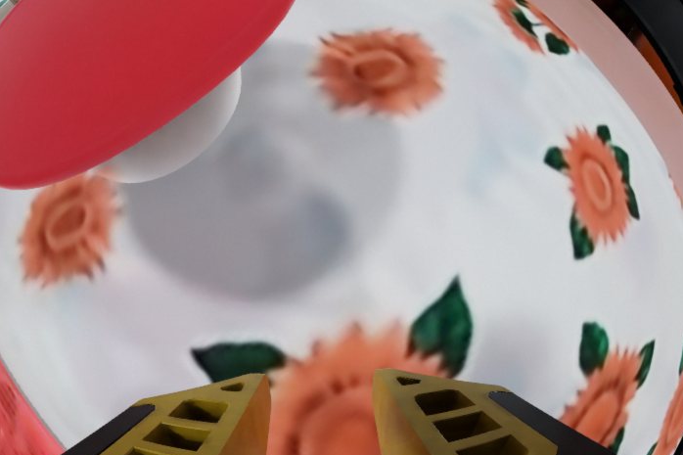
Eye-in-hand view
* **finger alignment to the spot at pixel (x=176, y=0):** left by 1.5 inches, up by 4.3 inches
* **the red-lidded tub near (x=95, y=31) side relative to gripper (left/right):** left
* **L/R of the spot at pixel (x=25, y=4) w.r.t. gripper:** left
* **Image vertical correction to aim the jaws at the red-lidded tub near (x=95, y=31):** up
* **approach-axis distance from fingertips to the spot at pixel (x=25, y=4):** 1.0 inches
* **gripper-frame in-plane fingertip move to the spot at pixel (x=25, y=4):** left by 5.0 inches, up by 5.4 inches
